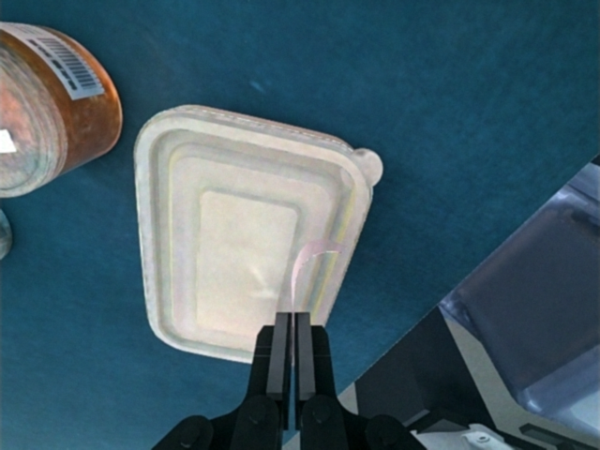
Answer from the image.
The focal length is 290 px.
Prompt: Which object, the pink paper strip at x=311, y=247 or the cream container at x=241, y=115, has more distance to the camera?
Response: The cream container

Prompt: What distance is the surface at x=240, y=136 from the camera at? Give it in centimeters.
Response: About 13.9 cm

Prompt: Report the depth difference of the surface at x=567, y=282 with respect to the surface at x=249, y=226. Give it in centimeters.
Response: About 17.1 cm

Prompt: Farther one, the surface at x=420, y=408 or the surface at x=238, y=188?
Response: The surface at x=420, y=408

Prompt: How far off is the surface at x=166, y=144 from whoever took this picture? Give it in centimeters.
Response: About 15.0 cm

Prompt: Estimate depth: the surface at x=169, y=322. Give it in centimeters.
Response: About 22.2 cm

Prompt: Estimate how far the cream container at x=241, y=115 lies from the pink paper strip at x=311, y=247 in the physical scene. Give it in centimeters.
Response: About 8.2 cm

